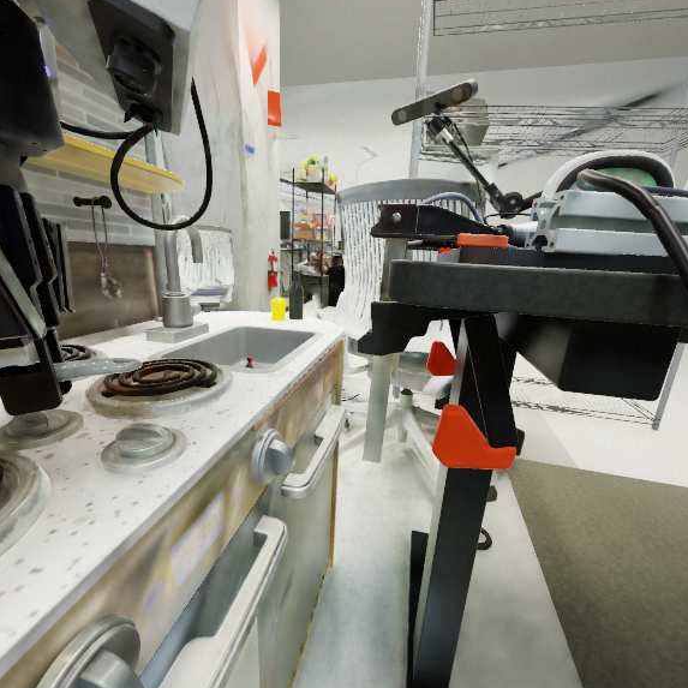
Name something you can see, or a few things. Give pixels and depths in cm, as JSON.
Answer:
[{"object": "orange pot", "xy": [66, 371], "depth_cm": 17.8}, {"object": "tap spout", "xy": [171, 250], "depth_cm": 51.9}, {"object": "hob knob", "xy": [137, 436], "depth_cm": 22.9}]

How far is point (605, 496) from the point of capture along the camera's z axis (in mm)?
1060

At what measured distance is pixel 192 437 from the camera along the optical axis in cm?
25.7

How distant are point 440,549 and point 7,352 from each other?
0.505 metres

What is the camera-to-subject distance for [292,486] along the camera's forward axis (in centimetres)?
40.1

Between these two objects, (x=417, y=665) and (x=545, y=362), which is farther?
(x=417, y=665)

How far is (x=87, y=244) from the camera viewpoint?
53.0 centimetres

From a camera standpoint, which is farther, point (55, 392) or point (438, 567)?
point (438, 567)

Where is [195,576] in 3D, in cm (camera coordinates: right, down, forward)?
(-10.7, 16.8, 23.4)

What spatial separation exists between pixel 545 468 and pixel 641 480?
1.035 ft

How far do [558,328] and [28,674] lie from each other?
0.915ft

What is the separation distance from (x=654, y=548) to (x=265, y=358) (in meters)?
1.129

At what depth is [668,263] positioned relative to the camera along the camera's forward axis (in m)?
0.231

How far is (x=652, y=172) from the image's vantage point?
1.658 ft

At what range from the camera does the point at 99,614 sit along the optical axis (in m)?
0.157

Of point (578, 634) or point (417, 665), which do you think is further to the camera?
point (578, 634)

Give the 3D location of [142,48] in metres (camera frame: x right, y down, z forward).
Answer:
(-0.081, -0.118, 0.136)

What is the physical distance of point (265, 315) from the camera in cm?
79.1
